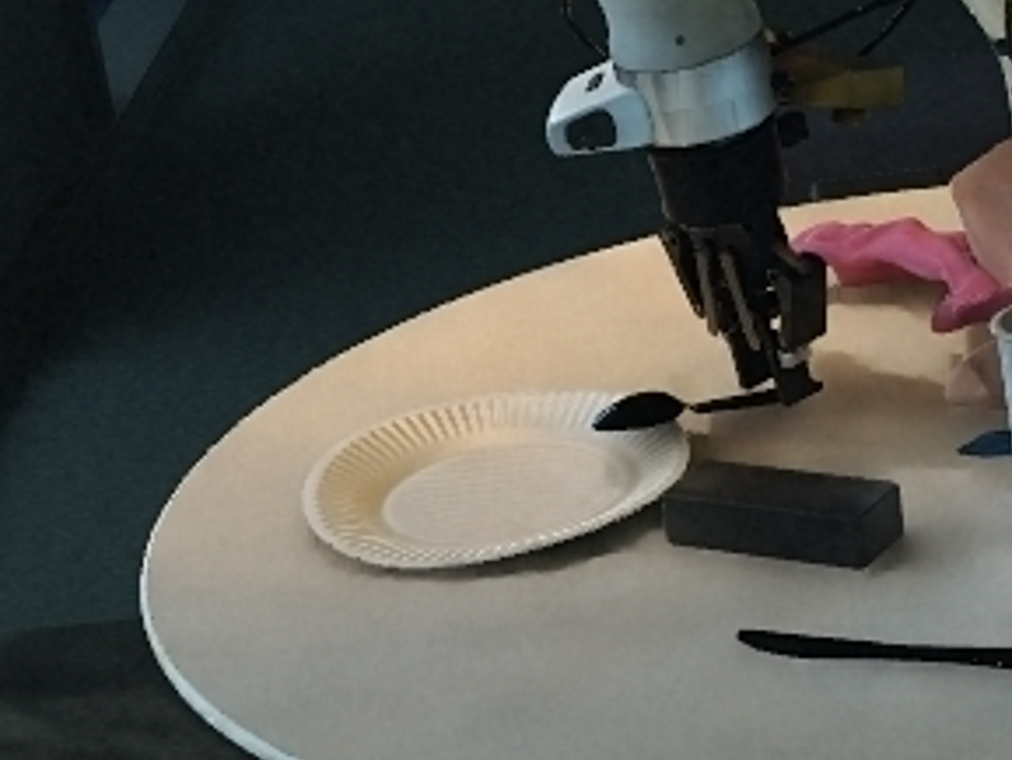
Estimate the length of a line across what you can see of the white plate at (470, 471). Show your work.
Physical size: about 22.4 cm
Opposite edges: (305, 514), (686, 437)
Apparent size = sqrt((686 - 305)^2 + (514 - 437)^2) = 389 px
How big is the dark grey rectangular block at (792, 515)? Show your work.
Physical size: about 13.4 cm
Opposite edges: (662, 500), (903, 529)
Apparent size = sqrt((903 - 662)^2 + (529 - 500)^2) = 243 px
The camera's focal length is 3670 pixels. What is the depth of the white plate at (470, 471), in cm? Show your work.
Distance from the camera = focal length * physical size / apparent size = 3670 * 22.4 / 389 = 211.3 cm
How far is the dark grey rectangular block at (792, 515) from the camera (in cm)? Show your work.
Distance from the camera = focal length * physical size / apparent size = 3670 * 13.4 / 243 = 202.4 cm
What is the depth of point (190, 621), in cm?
201.2
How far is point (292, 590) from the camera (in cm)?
203.3
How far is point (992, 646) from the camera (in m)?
1.867
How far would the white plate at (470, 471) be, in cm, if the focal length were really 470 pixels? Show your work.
Distance from the camera = focal length * physical size / apparent size = 470 * 22.4 / 389 = 27.1 cm
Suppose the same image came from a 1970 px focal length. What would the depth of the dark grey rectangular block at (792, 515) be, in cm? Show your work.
Distance from the camera = focal length * physical size / apparent size = 1970 * 13.4 / 243 = 108.6 cm
